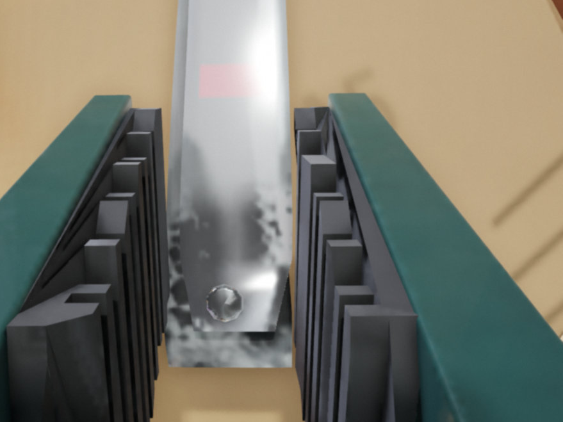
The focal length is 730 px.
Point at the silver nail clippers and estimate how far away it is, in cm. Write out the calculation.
Location: (211, 251)
Edges: (171, 111), (290, 112)
Size in the image = √((290 - 171)² + (112 - 111)²) = 119 px
Physical size ≈ 1.5 cm
Distance = focal length × physical size / size in the image = 730 × 1.5 / 119 = 9.2 cm
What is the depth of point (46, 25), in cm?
12.1
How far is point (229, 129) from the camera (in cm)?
8.5
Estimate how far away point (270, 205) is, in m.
0.08
